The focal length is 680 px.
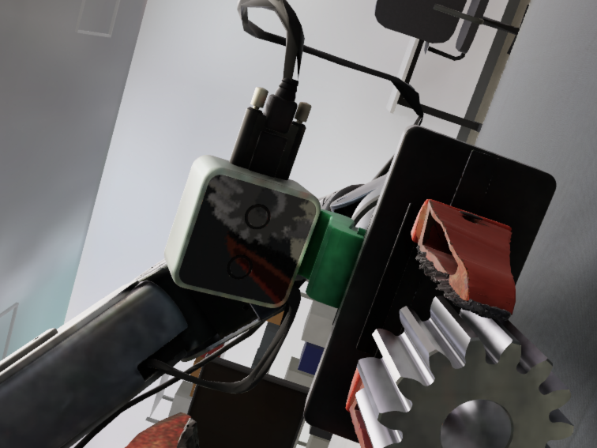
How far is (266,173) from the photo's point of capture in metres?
0.235

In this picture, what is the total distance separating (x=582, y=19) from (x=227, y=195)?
0.502 m

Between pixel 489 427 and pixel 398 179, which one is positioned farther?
pixel 398 179

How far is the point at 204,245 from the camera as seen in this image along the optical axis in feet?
0.729

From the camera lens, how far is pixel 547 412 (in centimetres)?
14.0

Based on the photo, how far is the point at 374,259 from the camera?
0.733 ft

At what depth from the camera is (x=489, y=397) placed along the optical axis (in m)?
0.138

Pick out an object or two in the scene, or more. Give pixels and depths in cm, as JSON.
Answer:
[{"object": "planetary gear", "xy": [463, 374], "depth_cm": 13.6}]

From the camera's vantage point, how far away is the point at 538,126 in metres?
0.624

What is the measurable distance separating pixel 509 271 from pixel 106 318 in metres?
0.438

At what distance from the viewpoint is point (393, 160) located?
22.3 cm

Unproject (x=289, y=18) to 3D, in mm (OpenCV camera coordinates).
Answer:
(-3, -66, 220)

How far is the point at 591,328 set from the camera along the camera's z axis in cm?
38.7

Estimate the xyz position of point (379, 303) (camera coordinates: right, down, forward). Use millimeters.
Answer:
(27, 26, 223)

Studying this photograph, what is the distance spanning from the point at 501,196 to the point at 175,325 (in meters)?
0.399

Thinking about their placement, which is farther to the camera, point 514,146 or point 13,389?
point 514,146

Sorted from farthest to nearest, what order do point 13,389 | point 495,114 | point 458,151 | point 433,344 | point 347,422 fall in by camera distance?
point 495,114 > point 13,389 > point 347,422 > point 458,151 > point 433,344

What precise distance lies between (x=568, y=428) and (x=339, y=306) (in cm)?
10.6
